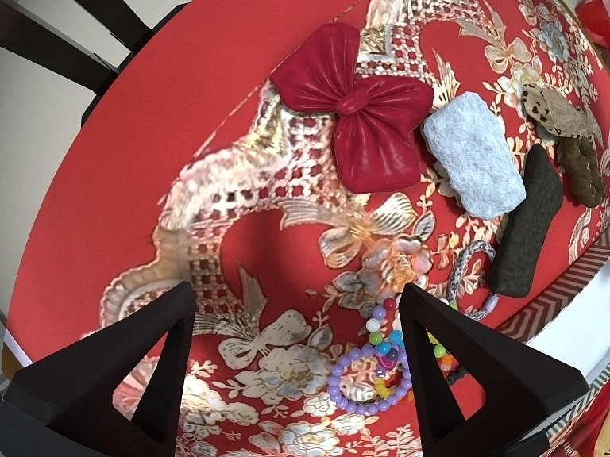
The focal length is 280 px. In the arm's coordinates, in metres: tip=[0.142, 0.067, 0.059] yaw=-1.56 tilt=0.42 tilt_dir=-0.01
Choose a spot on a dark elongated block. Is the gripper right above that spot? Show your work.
Dark elongated block: pixel (503, 273)
Where the gripper would land: (295, 256)
Offset right in the image ≈ 0.149 m
Offset up in the image ≈ -0.011 m
Image right, in the arm's axes = (cos(yaw), sin(yaw)) = (cos(-1.56), sin(-1.56)) = (0.011, -1.000)
Image up, in the arm's axes = (-sin(yaw), cos(yaw)) = (1.000, 0.011)
Move = offset right * image right + offset up * image up = 0.149 * (0.011, -1.000) + (-0.011) * (1.000, 0.011) = (-0.009, -0.149) m
Target = tip + move = (0.142, 0.067) + (-0.009, -0.149) = (0.133, -0.082) m
Distance to move = sqrt((-0.009)^2 + (-0.149)^2) = 0.149 m
Lined up (within 0.02 m)? 0.149 >= 0.02, so no
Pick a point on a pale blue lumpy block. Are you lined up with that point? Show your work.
Pale blue lumpy block: pixel (484, 170)
Where the gripper would land: (295, 256)
Offset right in the image ≈ 0.111 m
Offset up in the image ≈ 0.059 m
Image right, in the arm's axes = (cos(yaw), sin(yaw)) = (cos(-1.56), sin(-1.56)) = (0.011, -1.000)
Image up, in the arm's axes = (-sin(yaw), cos(yaw)) = (1.000, 0.011)
Move = offset right * image right + offset up * image up = 0.111 * (0.011, -1.000) + 0.059 * (1.000, 0.011) = (0.060, -0.110) m
Target = tip + move = (0.142, 0.067) + (0.060, -0.110) = (0.202, -0.043) m
Distance to move = sqrt(0.060^2 + (-0.110)^2) = 0.125 m
Lined up (within 0.02 m)? 0.125 >= 0.02, so no
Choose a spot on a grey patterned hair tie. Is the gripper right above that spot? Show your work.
Grey patterned hair tie: pixel (490, 252)
Where the gripper would land: (295, 256)
Offset right in the image ≈ 0.148 m
Offset up in the image ≈ 0.001 m
Image right, in the arm's axes = (cos(yaw), sin(yaw)) = (cos(-1.56), sin(-1.56)) = (0.011, -1.000)
Image up, in the arm's axes = (-sin(yaw), cos(yaw)) = (1.000, 0.011)
Move = offset right * image right + offset up * image up = 0.148 * (0.011, -1.000) + 0.001 * (1.000, 0.011) = (0.003, -0.148) m
Target = tip + move = (0.142, 0.067) + (0.003, -0.148) = (0.145, -0.081) m
Distance to move = sqrt(0.003^2 + (-0.148)^2) = 0.148 m
Lined up (within 0.02 m)? 0.148 >= 0.02, so no
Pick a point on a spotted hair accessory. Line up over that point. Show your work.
Spotted hair accessory: pixel (571, 129)
Where the gripper would land: (295, 256)
Offset right in the image ≈ 0.226 m
Offset up in the image ≈ 0.107 m
Image right, in the arm's axes = (cos(yaw), sin(yaw)) = (cos(-1.56), sin(-1.56)) = (0.011, -1.000)
Image up, in the arm's axes = (-sin(yaw), cos(yaw)) = (1.000, 0.011)
Move = offset right * image right + offset up * image up = 0.226 * (0.011, -1.000) + 0.107 * (1.000, 0.011) = (0.109, -0.225) m
Target = tip + move = (0.142, 0.067) + (0.109, -0.225) = (0.251, -0.158) m
Distance to move = sqrt(0.109^2 + (-0.225)^2) = 0.250 m
Lined up to begin with (within 0.02 m)? 0.250 >= 0.02, so no
